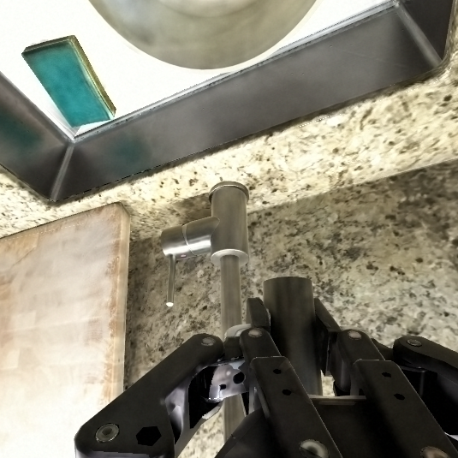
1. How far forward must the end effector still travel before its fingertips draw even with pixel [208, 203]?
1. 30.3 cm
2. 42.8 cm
1.
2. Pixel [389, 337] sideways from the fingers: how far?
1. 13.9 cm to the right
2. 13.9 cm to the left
1.
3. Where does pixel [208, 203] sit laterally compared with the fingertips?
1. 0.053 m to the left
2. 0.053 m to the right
1.
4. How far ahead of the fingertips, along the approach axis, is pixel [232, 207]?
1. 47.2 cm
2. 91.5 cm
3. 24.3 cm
3.
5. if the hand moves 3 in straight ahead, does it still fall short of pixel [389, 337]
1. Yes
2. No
1.
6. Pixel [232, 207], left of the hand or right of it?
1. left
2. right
1.
